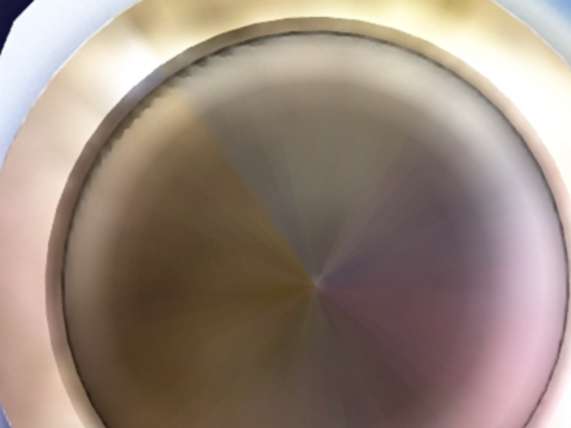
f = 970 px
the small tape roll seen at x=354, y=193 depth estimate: 7.8 cm
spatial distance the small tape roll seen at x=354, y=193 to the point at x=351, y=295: 0.8 cm
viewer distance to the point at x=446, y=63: 7.6 cm
